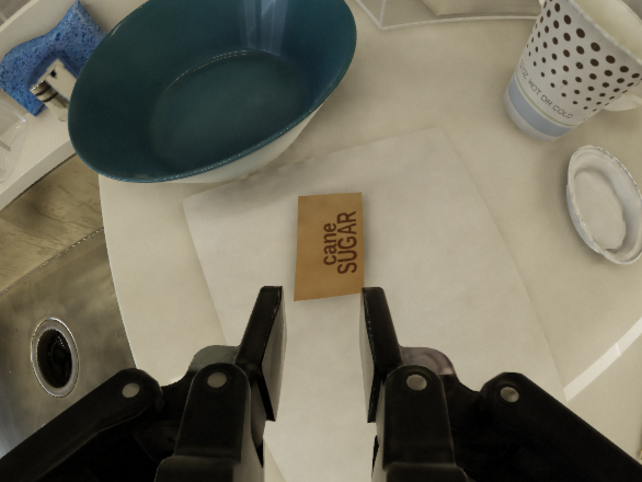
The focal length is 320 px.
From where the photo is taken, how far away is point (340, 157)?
0.197 metres

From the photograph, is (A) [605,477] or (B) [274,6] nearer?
(A) [605,477]

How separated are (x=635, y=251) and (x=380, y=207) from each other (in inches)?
8.06

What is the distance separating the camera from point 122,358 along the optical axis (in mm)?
333

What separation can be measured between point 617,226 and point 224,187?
0.954 feet

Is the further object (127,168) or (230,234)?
(230,234)

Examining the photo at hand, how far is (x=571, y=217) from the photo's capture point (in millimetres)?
183

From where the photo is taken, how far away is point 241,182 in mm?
193

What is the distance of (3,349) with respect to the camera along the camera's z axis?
13.20 inches

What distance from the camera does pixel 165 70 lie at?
0.207m

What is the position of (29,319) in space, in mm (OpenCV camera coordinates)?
(-457, 115, 349)

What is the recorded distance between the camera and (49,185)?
251 mm

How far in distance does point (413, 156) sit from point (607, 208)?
0.544 ft

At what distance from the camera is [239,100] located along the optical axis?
21.1 centimetres

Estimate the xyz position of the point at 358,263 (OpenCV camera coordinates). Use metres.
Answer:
(0.020, 0.012, 0.173)

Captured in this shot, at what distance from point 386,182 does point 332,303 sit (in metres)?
0.079

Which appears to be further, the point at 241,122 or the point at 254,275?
the point at 241,122
